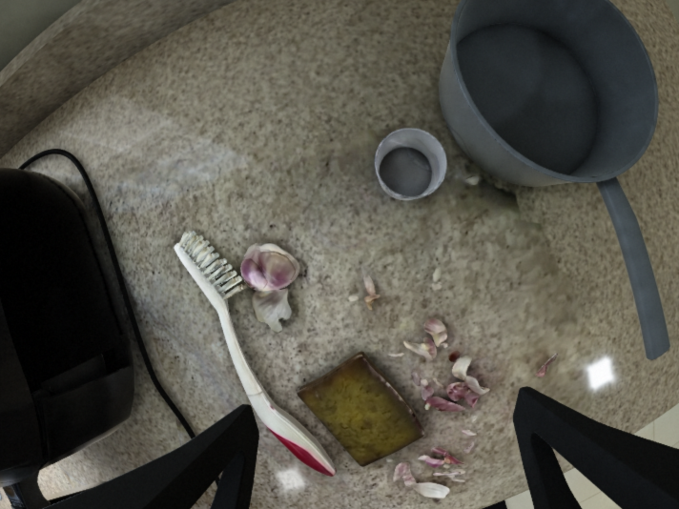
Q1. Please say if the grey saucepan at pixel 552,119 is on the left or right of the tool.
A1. From what I can see, right.

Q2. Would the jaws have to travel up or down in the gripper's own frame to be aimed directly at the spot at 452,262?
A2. To aim directly at the spot at 452,262, the end effector must shift, in its own frame, down.

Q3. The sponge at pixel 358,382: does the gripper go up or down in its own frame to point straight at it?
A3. The gripper should go down.

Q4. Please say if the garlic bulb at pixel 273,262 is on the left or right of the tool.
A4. From what I can see, left.

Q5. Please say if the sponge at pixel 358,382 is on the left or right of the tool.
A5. From what I can see, left.

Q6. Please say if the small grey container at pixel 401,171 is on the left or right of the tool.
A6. From what I can see, right.

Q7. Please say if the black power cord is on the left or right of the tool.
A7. From what I can see, left.

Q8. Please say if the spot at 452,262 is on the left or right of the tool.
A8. From what I can see, right.

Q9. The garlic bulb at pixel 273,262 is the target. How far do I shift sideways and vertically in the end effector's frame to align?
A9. The gripper should go 3.2 inches to the left and 1.0 inches down.

